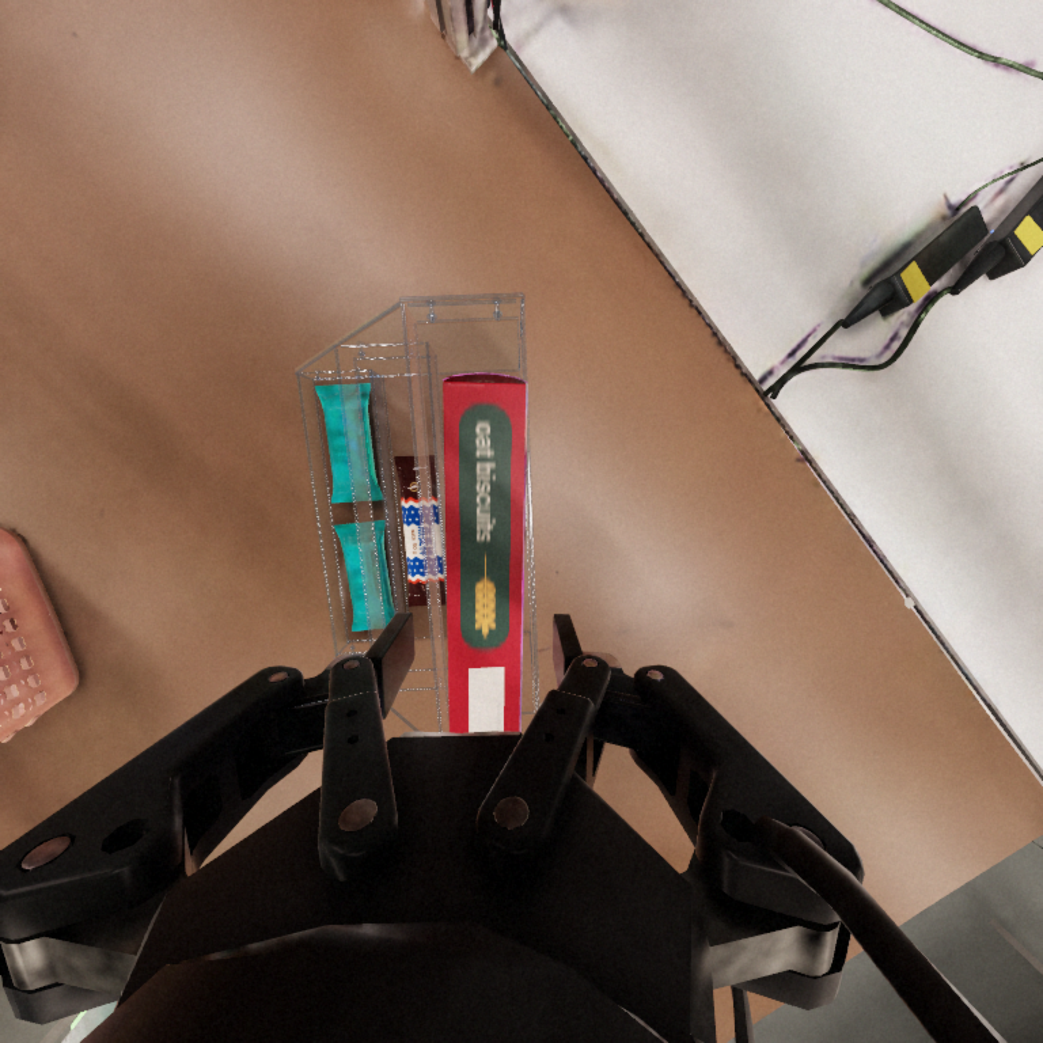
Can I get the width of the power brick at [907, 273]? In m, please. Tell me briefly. The span of the power brick at [907, 273] from edge to edge is 0.042 m.
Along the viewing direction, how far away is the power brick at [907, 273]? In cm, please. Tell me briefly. The power brick at [907, 273] sits 36.1 cm from the camera.
